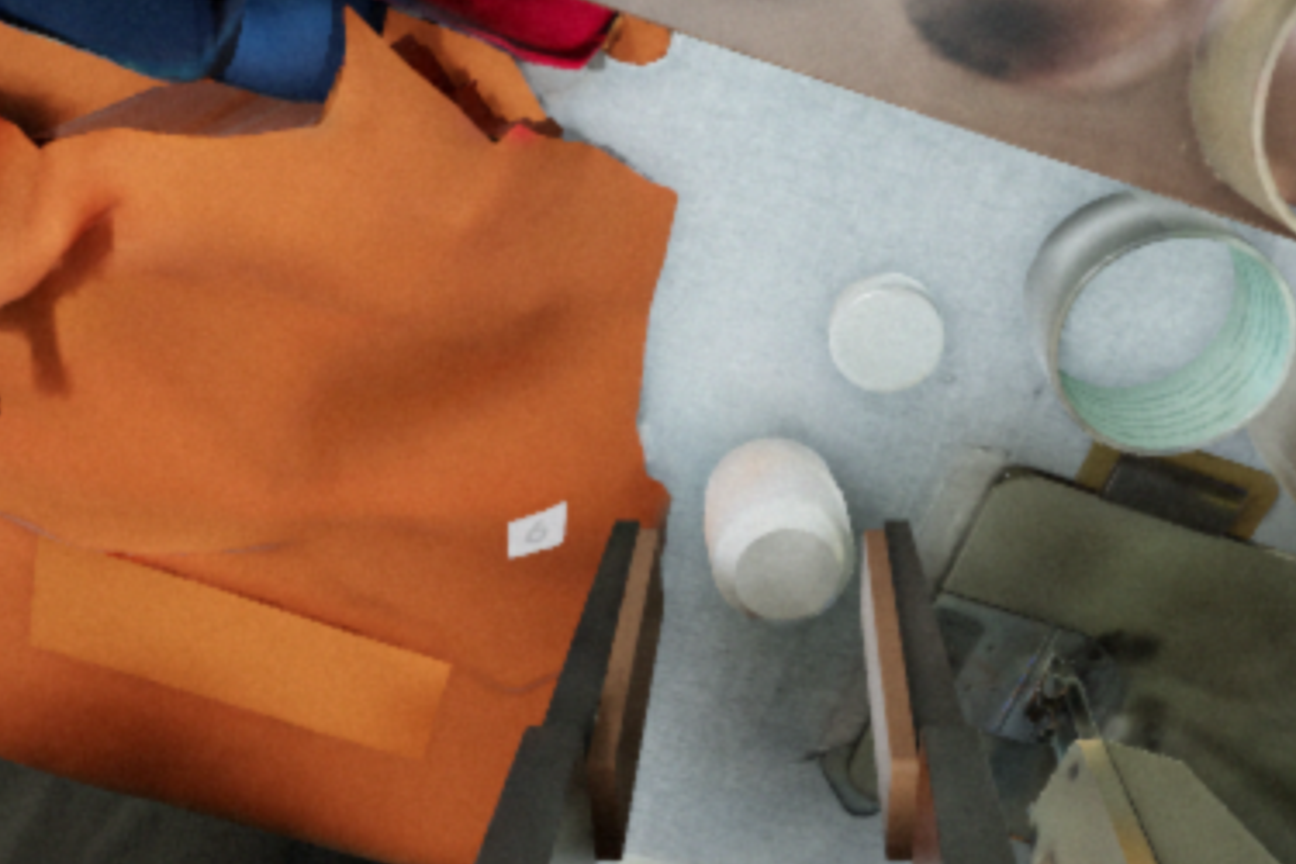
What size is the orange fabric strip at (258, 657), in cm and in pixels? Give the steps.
True span ≈ 16.5 cm
Opposite edges: (34, 588), (435, 712)
Apparent span = sqrt((435 - 34)^2 + (712 - 588)^2) = 420 px
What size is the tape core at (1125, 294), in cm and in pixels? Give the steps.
True span ≈ 9.2 cm
Opposite edges: (1057, 226), (1252, 421)
Apparent span = sqrt((1252 - 1057)^2 + (421 - 226)^2) = 276 px
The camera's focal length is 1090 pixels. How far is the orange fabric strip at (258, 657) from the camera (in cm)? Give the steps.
Depth = focal length * true span / apparent span = 1090 * 16.5 / 420 = 42.8 cm
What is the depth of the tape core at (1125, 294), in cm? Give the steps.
Depth = focal length * true span / apparent span = 1090 * 9.2 / 276 = 36.3 cm
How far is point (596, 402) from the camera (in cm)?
40.0
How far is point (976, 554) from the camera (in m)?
0.443
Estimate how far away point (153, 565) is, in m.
0.436
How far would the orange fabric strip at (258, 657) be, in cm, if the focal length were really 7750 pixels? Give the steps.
Depth = focal length * true span / apparent span = 7750 * 16.5 / 420 = 304.5 cm
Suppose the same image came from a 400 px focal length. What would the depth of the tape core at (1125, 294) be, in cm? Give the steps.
Depth = focal length * true span / apparent span = 400 * 9.2 / 276 = 13.3 cm
